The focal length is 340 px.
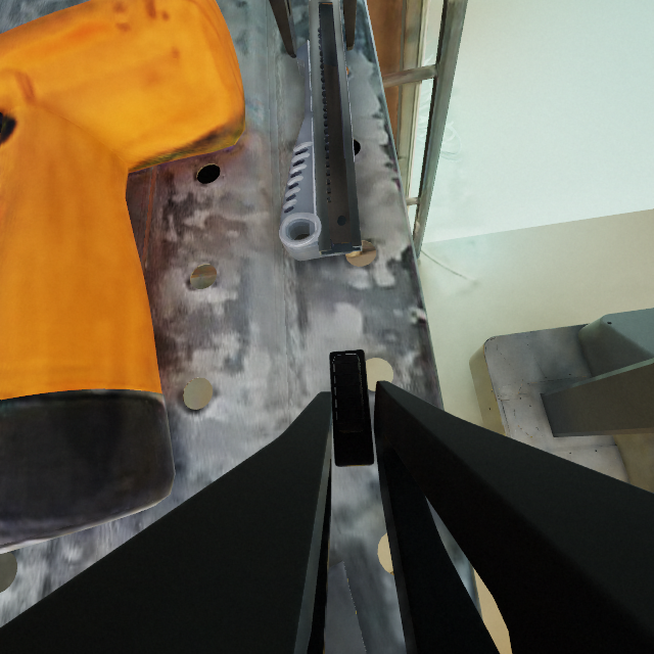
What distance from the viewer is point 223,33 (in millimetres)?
137

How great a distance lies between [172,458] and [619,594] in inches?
4.62

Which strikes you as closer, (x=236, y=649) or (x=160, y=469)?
(x=236, y=649)

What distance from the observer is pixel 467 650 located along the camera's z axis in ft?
0.171

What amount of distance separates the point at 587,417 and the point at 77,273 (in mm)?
984

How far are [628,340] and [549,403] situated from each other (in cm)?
24.3

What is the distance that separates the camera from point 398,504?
67mm

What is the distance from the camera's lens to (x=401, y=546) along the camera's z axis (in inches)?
2.45

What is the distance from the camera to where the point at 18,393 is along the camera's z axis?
88 millimetres

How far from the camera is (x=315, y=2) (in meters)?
0.180

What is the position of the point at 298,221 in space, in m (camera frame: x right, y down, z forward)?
(-0.011, -0.042, 0.138)

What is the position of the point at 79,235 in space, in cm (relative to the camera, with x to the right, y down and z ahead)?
(-8.2, -3.0, 11.3)

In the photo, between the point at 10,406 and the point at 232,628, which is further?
the point at 10,406

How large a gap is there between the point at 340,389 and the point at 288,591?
6.5cm

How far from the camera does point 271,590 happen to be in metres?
0.023

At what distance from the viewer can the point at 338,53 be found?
16.4 cm

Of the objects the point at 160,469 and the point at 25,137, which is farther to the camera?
the point at 25,137
